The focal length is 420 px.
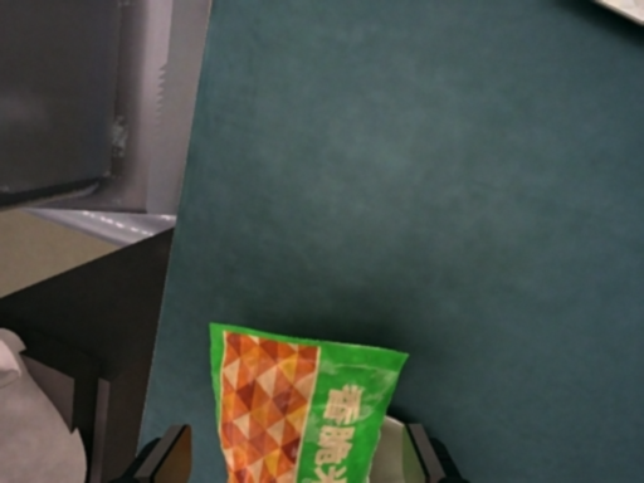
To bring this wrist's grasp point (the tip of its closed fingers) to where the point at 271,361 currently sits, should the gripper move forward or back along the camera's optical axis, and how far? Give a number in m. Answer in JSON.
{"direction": "forward", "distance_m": 0.035}

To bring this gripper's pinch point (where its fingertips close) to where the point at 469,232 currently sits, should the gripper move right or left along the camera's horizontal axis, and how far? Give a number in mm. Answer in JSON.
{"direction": "right", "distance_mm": 82}

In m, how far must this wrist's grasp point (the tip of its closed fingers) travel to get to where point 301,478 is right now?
0.040

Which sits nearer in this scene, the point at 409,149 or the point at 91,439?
the point at 409,149

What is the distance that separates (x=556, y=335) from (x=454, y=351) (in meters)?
0.049

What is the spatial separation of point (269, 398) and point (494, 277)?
12.6 cm

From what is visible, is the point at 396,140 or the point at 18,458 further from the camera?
the point at 18,458

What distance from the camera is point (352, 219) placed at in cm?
21.9

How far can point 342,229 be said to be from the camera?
0.222 metres

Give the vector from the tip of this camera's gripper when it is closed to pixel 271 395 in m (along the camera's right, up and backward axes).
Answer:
(-0.015, 0.006, -0.032)

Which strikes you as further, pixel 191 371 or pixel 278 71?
pixel 191 371

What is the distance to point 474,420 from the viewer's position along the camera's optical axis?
23.2 centimetres

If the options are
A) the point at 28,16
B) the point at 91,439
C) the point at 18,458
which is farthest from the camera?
the point at 91,439

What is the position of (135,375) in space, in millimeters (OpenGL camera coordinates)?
(-150, -108, -339)

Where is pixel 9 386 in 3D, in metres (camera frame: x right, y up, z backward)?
(-0.209, -0.097, -0.282)

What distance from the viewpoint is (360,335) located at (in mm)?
237

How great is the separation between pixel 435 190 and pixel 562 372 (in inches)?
4.40

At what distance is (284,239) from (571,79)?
152mm

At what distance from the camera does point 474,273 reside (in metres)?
0.209

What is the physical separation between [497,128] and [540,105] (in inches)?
0.75

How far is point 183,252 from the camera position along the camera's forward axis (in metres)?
0.255

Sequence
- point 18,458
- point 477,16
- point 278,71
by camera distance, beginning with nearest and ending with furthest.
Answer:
1. point 477,16
2. point 278,71
3. point 18,458

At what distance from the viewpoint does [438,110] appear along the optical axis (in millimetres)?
193

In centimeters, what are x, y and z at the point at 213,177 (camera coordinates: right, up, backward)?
(-6.1, 3.5, -23.5)

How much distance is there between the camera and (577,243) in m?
0.192

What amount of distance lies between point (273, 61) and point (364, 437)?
0.187 meters

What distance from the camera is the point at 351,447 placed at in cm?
20.0
